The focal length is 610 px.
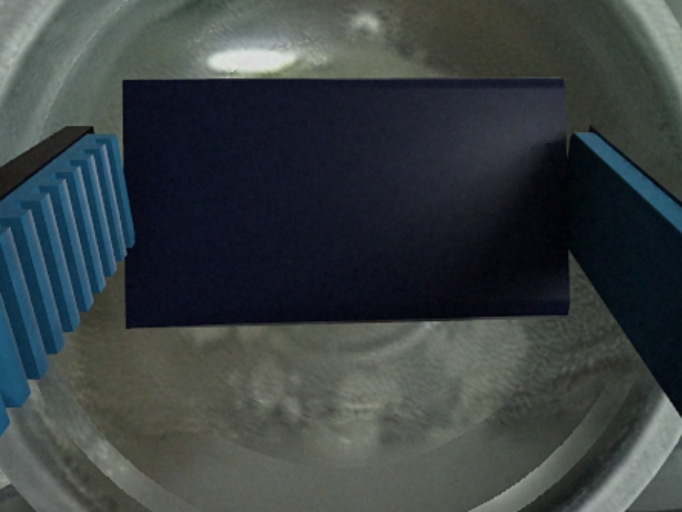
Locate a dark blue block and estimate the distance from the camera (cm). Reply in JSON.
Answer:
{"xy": [206, 160], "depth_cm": 8.8}

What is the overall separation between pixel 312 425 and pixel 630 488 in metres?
0.091

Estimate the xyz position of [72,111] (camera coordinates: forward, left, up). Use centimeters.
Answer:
(17.7, 7.5, 4.1)

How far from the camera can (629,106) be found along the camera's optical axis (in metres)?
0.167

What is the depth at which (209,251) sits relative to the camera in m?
0.088

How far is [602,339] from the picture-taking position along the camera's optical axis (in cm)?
17.5

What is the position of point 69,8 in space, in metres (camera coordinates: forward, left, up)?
(0.162, 0.070, 0.064)

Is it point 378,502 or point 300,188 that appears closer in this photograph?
point 300,188

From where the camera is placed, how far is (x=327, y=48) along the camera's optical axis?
0.636 feet

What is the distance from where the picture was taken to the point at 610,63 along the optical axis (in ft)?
0.544

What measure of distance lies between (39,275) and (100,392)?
0.125 m

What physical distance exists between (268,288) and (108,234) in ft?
0.072

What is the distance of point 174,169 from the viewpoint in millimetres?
89

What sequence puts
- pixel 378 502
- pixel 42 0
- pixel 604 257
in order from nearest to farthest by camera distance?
1. pixel 604 257
2. pixel 42 0
3. pixel 378 502

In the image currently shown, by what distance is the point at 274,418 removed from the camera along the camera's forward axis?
7.59 inches

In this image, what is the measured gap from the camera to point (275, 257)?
88 mm

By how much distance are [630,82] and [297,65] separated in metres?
0.101
